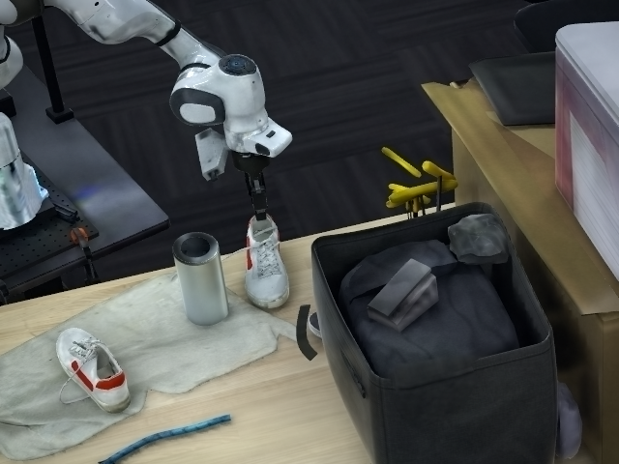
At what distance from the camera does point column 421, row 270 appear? about 7.3 ft
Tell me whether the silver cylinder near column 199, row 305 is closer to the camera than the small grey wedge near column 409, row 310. no
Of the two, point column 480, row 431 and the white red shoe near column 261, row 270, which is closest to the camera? point column 480, row 431
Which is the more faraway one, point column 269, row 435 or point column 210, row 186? point column 210, row 186
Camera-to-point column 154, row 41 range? about 9.0 ft
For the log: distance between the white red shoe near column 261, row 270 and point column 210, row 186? about 6.2 ft
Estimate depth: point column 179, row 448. about 8.1 ft
